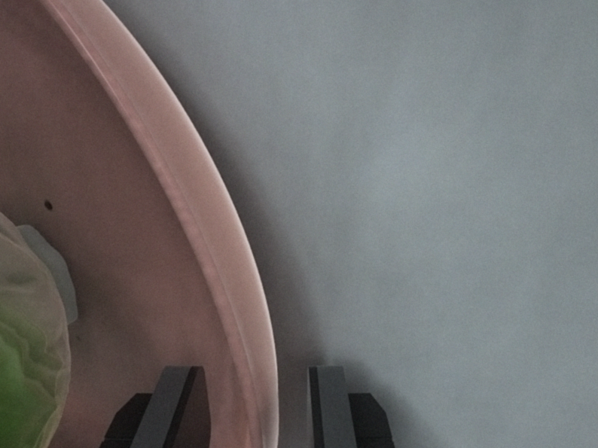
I'm the arm. In my wrist camera, how far is the spot at (342, 1) above or below where I'm pointing (centimeters)? Answer in JSON. Positive means down.
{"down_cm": -7.2}
I'm the arm. In my wrist camera, how far is the spot at (3, 388) above or below where I'm pointing (centimeters)? Answer in JSON. Use signs: + is down.
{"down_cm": -0.4}
To get my fingers lined up with the spot at (342, 1), which way and how far do I move sideways (centimeters)? Answer in JSON. Count right as positive.
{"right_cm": 1.5}
Left or right of the claw is the spot at (3, 388)? Answer in JSON.
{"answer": "left"}
Ignoring left-right and up-down, how far ahead of the fingers along the gripper's pointing direction is the spot at (3, 388) (centimeters)? Answer in JSON.
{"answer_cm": 0.6}
